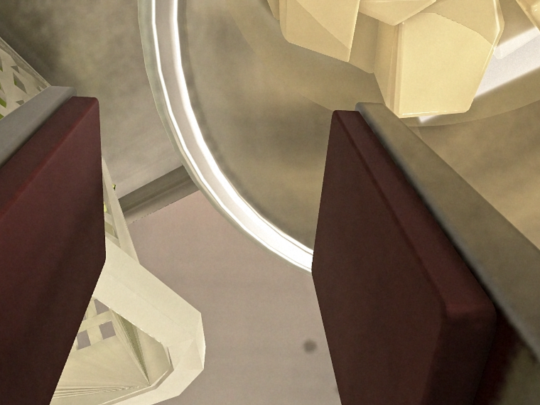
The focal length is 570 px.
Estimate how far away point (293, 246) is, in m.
0.145
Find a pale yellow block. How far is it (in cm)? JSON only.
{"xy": [418, 77], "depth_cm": 18.4}
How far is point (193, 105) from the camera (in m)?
0.113
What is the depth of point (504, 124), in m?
0.198
